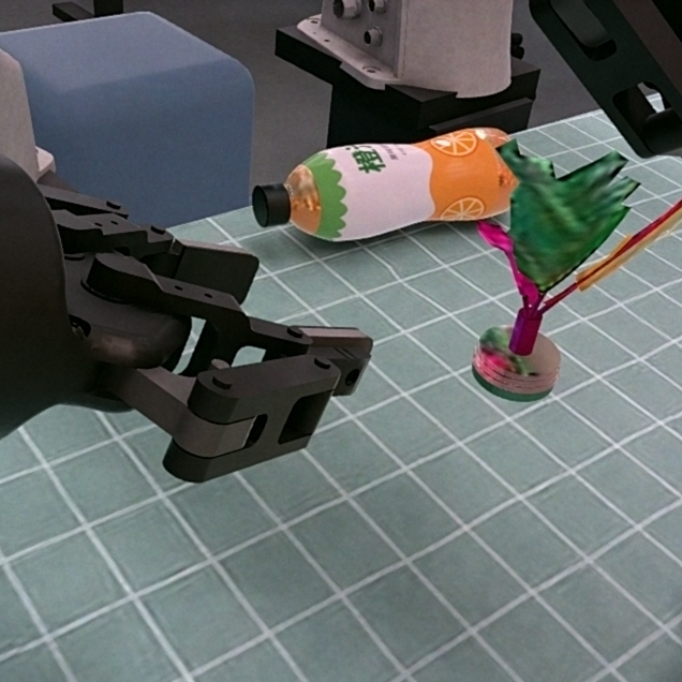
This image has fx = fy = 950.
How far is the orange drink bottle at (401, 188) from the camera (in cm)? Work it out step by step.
Actual size ≈ 5.6 cm
Edge pixels: (395, 144), (407, 225)
Size in pixels = √((407 - 395)² + (225 - 144)²) = 82 px
Depth = focal length × actual size / size in pixels = 950 × 5.6 / 82 = 64.9 cm
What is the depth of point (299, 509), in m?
0.463
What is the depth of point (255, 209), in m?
0.640
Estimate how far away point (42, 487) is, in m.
0.457
